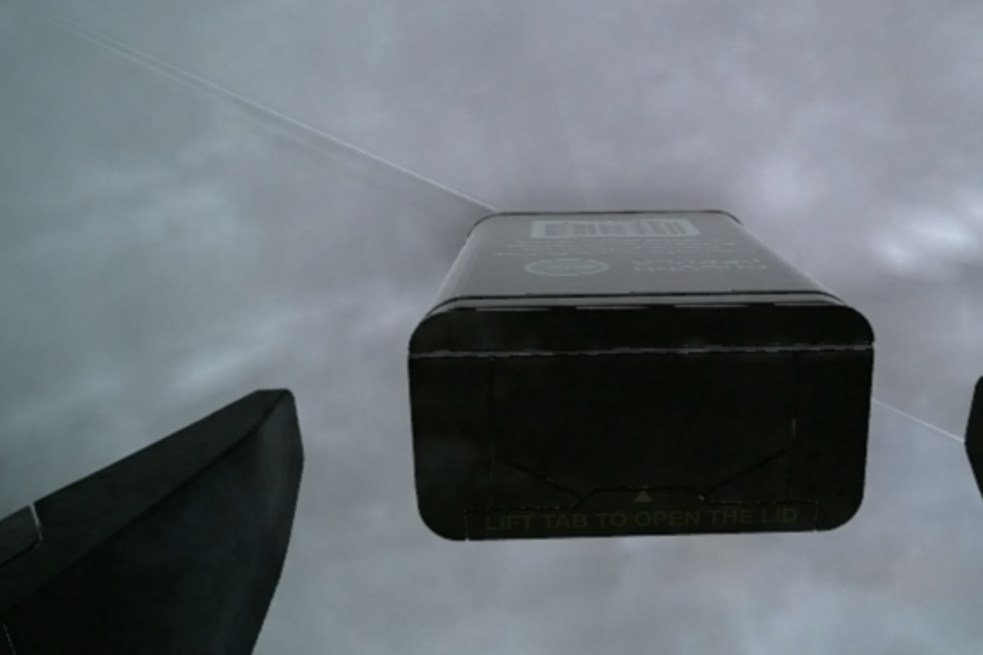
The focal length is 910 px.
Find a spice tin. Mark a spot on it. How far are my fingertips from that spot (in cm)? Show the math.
Where the fingertips would meet: pixel (636, 429), depth ≈ 11.2 cm
Spice tin: pixel (569, 380), depth ≈ 11.2 cm
Ahead = object depth - fingertip depth = 11.2 - 11.2 = 0.0 cm
Right of the fingertips ≈ -0.8 cm
Down from the fingertips ≈ -0.6 cm
Total distance = √(ahead² + right² + down²) = √(0.0² + (-0.8)² + (-0.6)²) = 1.0 cm
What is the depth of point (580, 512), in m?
0.116
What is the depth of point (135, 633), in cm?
7.1
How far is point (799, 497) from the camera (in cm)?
11.7
